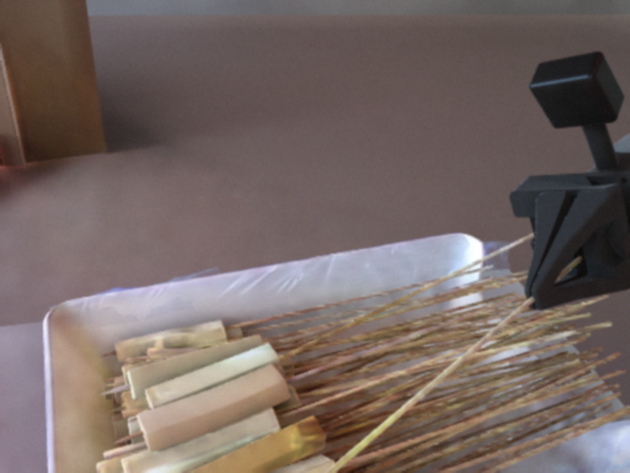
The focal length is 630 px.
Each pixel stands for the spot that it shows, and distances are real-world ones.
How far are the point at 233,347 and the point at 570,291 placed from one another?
0.700 ft

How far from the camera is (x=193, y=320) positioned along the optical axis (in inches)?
20.06

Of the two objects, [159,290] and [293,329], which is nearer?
[159,290]

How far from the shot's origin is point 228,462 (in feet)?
1.146

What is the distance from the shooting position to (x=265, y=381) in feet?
1.251

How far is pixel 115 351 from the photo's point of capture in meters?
0.476

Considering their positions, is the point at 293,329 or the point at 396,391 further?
the point at 293,329

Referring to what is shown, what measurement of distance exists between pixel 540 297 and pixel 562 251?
30 mm

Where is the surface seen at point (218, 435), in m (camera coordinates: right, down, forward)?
(-0.056, 0.115, 0.363)

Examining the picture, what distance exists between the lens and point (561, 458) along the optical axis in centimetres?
45.6

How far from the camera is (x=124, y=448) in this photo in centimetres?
38.3

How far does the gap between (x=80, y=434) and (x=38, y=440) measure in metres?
0.067

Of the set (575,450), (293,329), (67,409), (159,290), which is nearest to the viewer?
(67,409)

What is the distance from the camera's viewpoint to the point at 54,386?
41.1 centimetres

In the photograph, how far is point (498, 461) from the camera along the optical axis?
0.404 m

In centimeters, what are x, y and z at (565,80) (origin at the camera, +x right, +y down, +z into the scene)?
(14.7, -9.2, 37.0)

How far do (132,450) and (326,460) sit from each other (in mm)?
120
